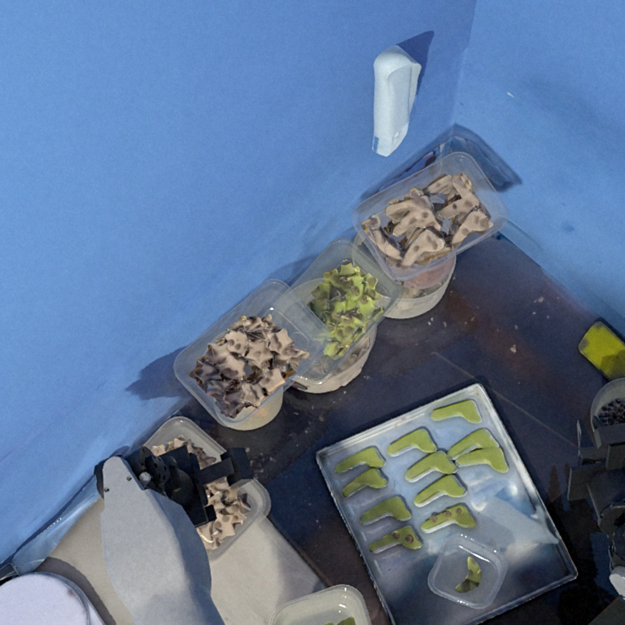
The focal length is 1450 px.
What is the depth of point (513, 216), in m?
2.140
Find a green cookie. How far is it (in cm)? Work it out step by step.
Pixel: (439, 456)
Edges: (408, 470), (451, 460)
Size in the image = √((451 - 408)² + (470 - 460)²) = 44 px
Real size ≈ 6.2 cm
Depth = focal length × real size / size in the image = 1450 × 6.2 / 44 = 204.3 cm
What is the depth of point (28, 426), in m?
1.680
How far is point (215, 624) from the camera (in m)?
1.578
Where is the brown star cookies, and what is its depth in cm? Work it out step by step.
Pixel: (228, 374)
Edges: (210, 396), (286, 329)
Size in the image = √((286 - 210)² + (396 - 329)²) = 101 px
Real size ≈ 13.4 cm
Depth = focal length × real size / size in the image = 1450 × 13.4 / 101 = 192.4 cm
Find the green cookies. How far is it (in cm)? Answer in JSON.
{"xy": [350, 324], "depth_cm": 202.0}
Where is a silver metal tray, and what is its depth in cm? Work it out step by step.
Pixel: (540, 548)
Edges: (400, 415), (492, 616)
Size in the image = √((492 - 400)² + (616 - 415)²) = 221 px
Real size ≈ 30.6 cm
Depth = focal length × real size / size in the image = 1450 × 30.6 / 221 = 200.8 cm
